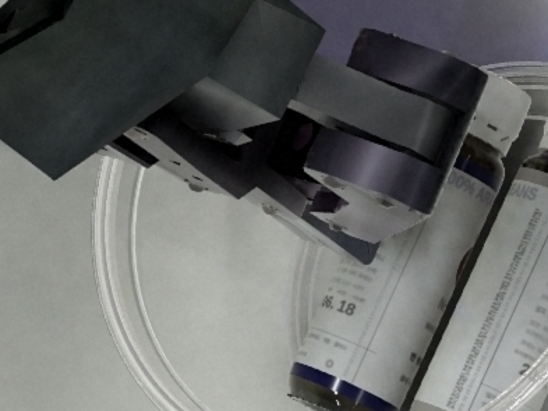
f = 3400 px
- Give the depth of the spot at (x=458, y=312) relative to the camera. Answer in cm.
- Close to 68.9 centimeters.
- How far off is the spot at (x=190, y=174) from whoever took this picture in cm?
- Somewhere near 60.1 centimeters.
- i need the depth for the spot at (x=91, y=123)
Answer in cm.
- Maybe 54.2 centimeters.
